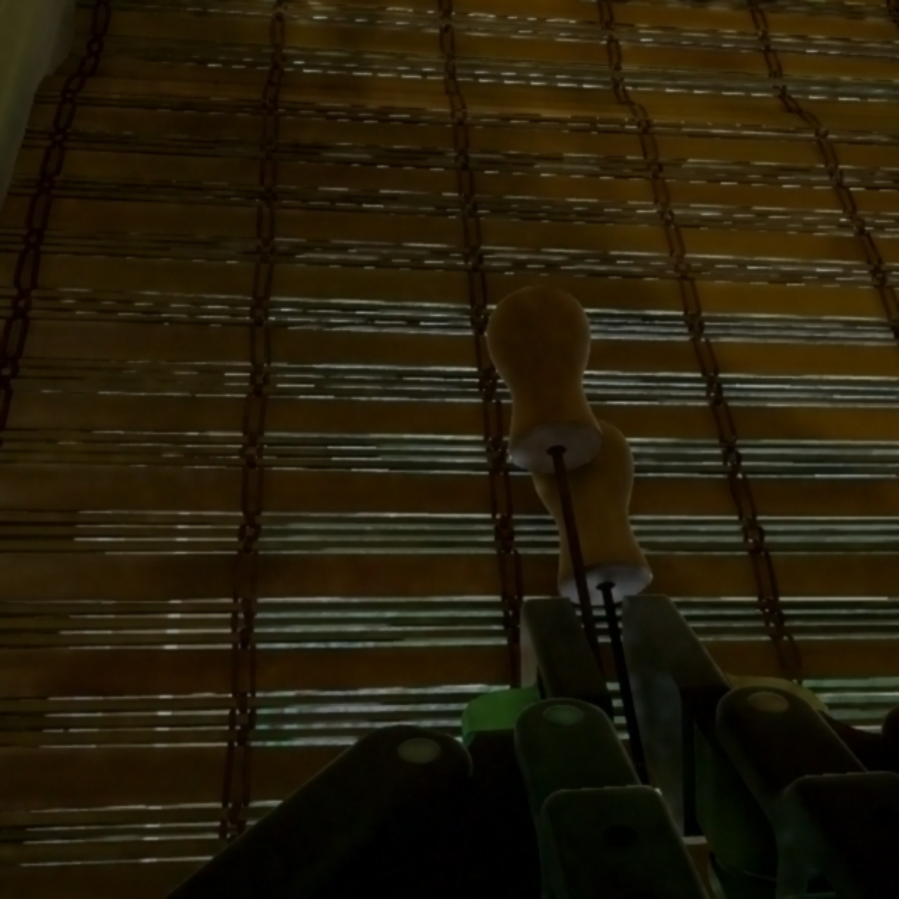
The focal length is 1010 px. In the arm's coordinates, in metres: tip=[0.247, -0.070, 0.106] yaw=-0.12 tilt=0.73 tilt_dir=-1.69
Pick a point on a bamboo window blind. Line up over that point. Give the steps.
Bamboo window blind: pixel (101, 176)
Where the gripper would land: (585, 599)
Offset right in the picture ≈ -0.100 m
Offset up in the picture ≈ -0.008 m (as if seen from straight overhead; perspective puts the point's pixel above the landing spot)
Picture right, in the arm's axes = (cos(yaw), sin(yaw)) = (cos(-0.12), sin(-0.12)) = (0.993, -0.120)
Picture up, in the arm's axes = (-sin(yaw), cos(yaw)) = (0.120, 0.993)
Move = offset right × picture right + offset up × picture up = -0.100 × (0.993, -0.120) + (-0.008) × (0.120, 0.993) = (-0.100, 0.004) m
New position = tip + move = (0.247, -0.070) + (-0.100, 0.004) = (0.147, -0.066) m
Length of the move = √((-0.100)² + 0.004²) = 0.100 m
Lined up before moving (within 0.02 m)? 0.100 ≥ 0.02, so no
